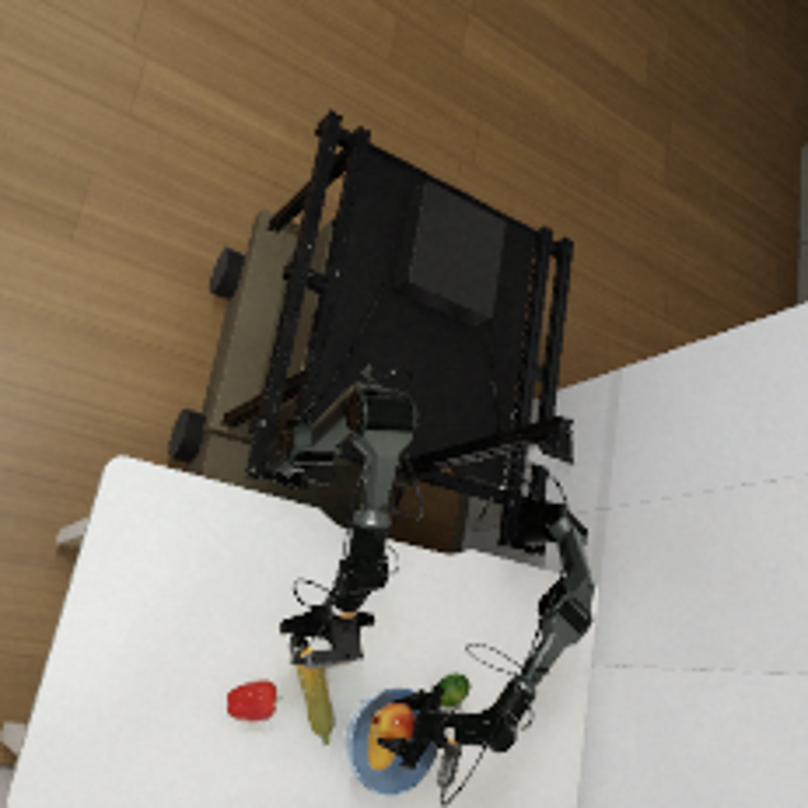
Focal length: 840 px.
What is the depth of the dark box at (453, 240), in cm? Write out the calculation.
True size ≈ 27.3 cm
Endpoints: (441, 311), (461, 200)
Apparent size = √((461 - 441)² + (311 - 200)²) = 113 px
Depth = focal length × true size / apparent size = 840 × 27.3 / 113 = 202.9 cm
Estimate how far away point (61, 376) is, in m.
2.153
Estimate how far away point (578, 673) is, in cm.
205.2
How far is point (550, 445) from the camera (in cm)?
141.2
